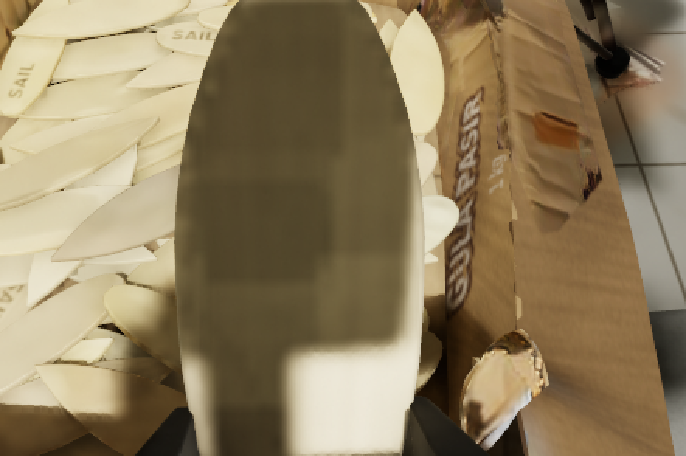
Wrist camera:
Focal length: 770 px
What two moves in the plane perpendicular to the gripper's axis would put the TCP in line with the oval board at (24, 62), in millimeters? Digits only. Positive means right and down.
(-150, 44)
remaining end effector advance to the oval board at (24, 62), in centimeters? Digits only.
36.7
